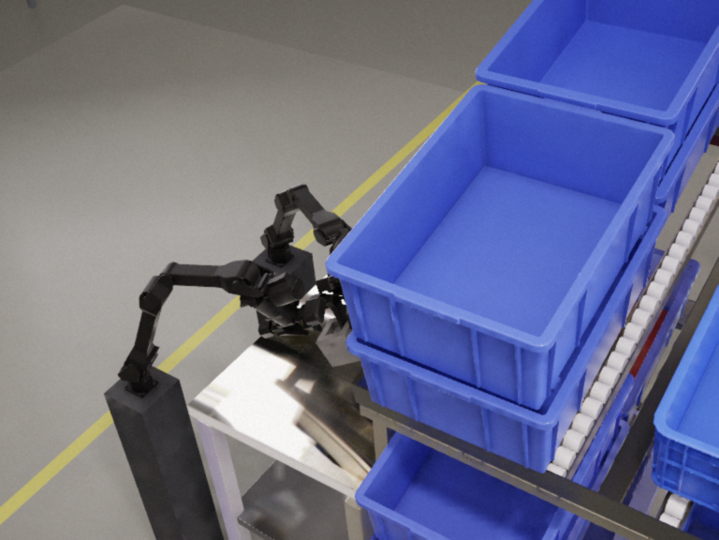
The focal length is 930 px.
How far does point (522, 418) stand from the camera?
1.35 metres

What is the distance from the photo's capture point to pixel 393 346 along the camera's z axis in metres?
1.45

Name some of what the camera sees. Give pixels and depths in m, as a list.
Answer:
- shelf bin (507,278): 1.535 m

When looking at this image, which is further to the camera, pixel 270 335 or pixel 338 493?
pixel 338 493

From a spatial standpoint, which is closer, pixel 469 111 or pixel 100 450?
pixel 469 111

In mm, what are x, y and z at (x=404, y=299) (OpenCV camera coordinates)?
(64, 41, 1306)

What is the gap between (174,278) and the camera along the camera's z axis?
2123mm

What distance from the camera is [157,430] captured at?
8.063ft

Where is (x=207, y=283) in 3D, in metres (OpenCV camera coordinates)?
(-0.343, 0.031, 2.103)

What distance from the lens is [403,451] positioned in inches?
72.72

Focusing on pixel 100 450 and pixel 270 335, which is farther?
pixel 100 450

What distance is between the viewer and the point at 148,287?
2.18 meters

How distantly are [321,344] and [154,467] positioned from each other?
65.8cm

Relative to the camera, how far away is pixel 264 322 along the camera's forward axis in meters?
2.21

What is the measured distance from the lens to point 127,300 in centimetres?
388.4

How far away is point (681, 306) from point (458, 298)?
0.85 meters

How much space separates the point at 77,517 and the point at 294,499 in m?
0.86

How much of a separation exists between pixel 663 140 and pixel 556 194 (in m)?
0.24
